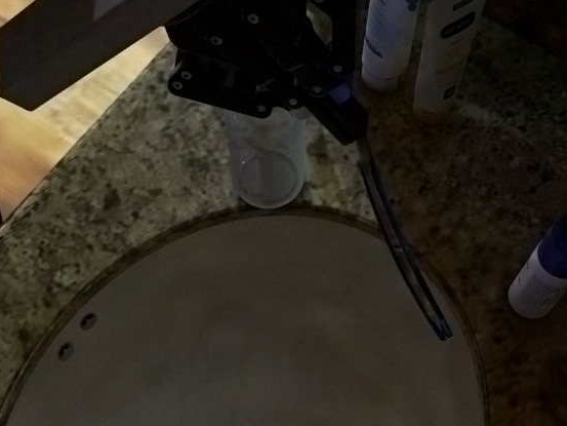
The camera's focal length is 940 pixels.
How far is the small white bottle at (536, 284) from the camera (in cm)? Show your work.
Physical span ~ 3.4 cm
Edges: (519, 273), (558, 299)
Apparent span = sqrt((558 - 519)**2 + (299 - 273)**2) = 47 px
Depth = focal length * physical span / apparent span = 940 * 3.4 / 47 = 68.0 cm
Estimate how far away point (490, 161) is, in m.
0.783
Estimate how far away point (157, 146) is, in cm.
79.4
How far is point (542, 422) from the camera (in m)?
0.704
